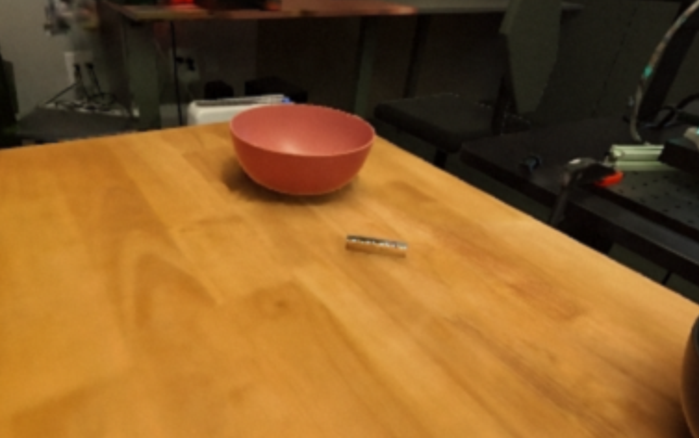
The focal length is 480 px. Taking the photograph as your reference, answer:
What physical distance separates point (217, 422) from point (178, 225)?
23.6 centimetres

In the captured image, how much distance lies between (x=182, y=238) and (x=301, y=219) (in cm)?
12.6

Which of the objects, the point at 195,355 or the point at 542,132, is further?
the point at 542,132

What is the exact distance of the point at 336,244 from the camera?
0.47 metres

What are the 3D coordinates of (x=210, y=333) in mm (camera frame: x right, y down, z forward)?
(-105, 85, 343)

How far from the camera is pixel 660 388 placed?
14.47 inches

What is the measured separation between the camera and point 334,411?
0.993 feet

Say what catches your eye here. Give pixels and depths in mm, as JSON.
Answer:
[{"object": "short bar", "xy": [373, 247], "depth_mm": 462}, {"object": "light red bowl", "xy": [303, 151], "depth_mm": 639}]

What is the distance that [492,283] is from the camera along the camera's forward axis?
0.45 m

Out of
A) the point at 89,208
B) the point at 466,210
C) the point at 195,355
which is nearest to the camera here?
the point at 195,355

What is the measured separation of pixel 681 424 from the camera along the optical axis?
1.121 ft

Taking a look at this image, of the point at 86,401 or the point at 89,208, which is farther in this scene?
the point at 89,208

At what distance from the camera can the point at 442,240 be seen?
507 millimetres

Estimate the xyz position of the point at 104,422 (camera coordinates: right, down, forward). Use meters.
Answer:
(-0.147, 0.122, 0.266)

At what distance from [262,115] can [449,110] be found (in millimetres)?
1400

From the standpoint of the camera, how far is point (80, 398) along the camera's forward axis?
0.28 meters

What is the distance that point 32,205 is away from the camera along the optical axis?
1.504 ft

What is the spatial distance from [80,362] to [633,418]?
0.37 metres
